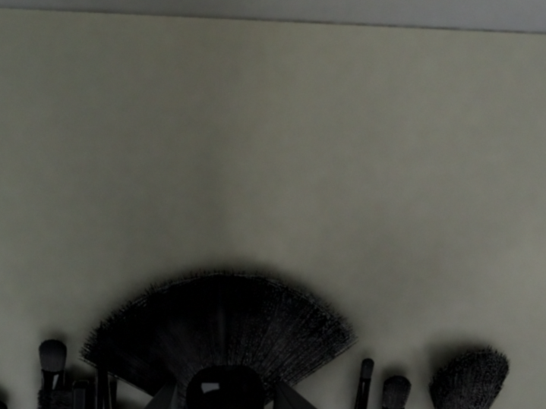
Input: Estimate how far from the lens the large black fan brush located at (272, 328) is.
Output: About 0.100 m
Input: Estimate how far from the lens the surface at (360, 45) is.
Output: About 0.107 m
Input: the depth at the surface at (109, 137)?
Output: About 0.093 m
Input: what's the real distance the surface at (79, 383) to the large black fan brush located at (272, 328)
Output: About 0.067 m
